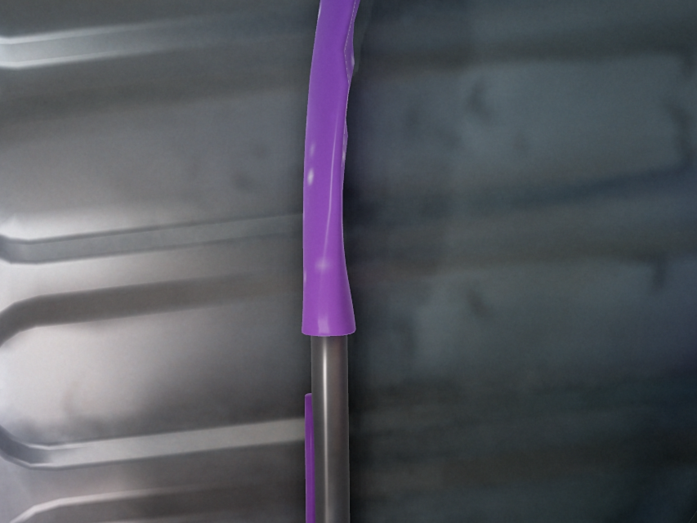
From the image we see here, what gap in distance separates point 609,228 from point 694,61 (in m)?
0.039

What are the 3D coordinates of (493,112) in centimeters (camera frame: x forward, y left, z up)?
(11.1, -3.0, 3.1)

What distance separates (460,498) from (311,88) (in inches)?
3.35

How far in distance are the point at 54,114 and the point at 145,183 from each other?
0.024 meters

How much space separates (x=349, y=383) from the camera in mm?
108

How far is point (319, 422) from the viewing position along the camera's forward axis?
0.086 m

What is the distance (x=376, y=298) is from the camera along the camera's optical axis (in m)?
0.109

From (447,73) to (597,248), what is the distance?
0.049 meters

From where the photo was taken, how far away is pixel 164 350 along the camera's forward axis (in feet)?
0.353

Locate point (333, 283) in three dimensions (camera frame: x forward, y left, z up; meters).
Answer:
(0.081, 0.002, -0.003)

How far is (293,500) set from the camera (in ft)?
0.354

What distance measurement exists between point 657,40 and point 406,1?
54 millimetres

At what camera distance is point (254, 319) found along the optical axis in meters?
0.108

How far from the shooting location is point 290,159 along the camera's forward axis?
10.9cm

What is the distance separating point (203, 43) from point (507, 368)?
9.4cm

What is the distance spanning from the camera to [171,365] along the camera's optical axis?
10.8 cm

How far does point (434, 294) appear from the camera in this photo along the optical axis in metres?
0.109

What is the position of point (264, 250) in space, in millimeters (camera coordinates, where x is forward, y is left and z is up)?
(111, 18, 2)
